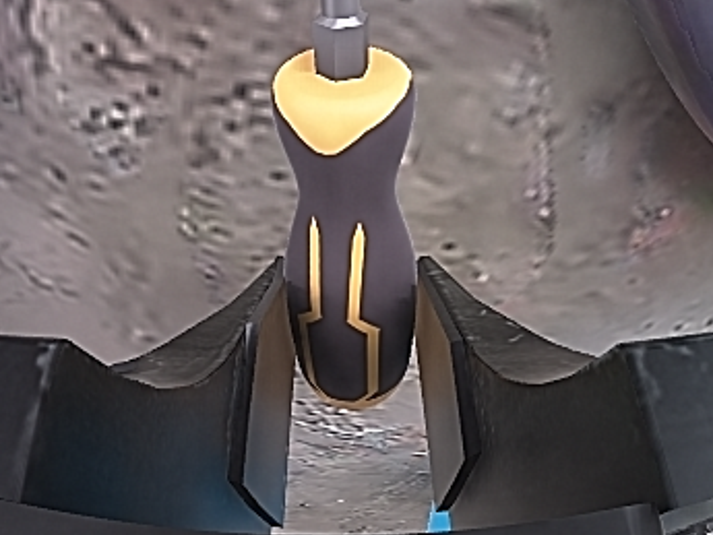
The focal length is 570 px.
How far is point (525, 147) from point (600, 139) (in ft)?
0.083

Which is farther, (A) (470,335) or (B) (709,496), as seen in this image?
(A) (470,335)

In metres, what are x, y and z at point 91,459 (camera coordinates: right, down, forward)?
(-0.020, 0.015, 0.039)

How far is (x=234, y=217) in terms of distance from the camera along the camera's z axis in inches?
7.30

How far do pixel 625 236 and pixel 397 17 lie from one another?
0.410 ft

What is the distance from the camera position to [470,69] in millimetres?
146

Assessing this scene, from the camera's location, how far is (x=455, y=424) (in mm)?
89

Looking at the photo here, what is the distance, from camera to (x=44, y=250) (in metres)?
0.196

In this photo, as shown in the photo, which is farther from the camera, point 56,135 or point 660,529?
point 56,135

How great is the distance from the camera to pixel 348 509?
41.7 cm

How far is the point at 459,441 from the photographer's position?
0.280 ft

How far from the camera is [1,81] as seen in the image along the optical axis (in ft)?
0.463

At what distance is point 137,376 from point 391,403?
22.6 cm

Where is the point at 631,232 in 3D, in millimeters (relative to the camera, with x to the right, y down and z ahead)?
(105, -11, 198)

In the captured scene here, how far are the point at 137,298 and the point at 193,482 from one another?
0.549 feet

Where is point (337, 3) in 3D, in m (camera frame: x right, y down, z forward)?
(-0.003, -0.040, 0.079)

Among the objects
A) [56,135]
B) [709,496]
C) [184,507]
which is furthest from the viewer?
[56,135]

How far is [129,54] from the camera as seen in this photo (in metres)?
0.139

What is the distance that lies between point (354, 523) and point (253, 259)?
33.5 centimetres

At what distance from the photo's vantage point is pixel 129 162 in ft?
0.545

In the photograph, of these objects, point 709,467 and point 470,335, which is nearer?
point 709,467

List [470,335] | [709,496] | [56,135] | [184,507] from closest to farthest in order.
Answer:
[709,496], [184,507], [470,335], [56,135]

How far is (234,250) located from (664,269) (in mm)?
175
